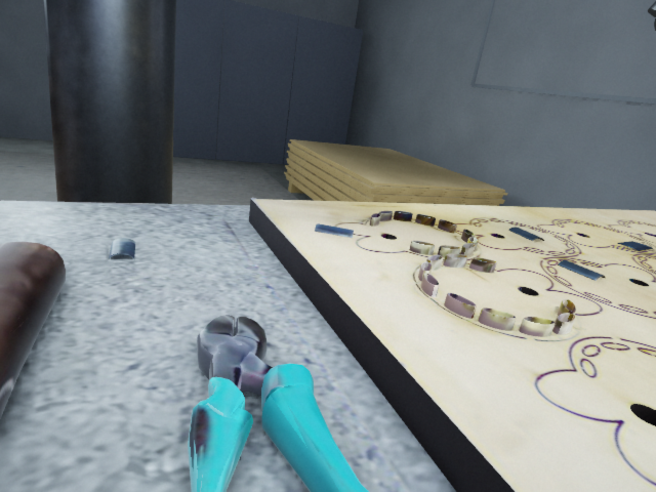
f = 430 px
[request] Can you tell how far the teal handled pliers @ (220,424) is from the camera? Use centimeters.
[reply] 11.6 cm
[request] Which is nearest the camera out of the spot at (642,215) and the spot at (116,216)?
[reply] the spot at (116,216)
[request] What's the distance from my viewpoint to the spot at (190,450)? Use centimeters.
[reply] 11.2 cm
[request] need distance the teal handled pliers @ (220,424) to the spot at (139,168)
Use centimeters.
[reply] 46.5 cm
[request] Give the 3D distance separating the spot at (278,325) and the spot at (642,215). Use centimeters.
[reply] 48.6 cm
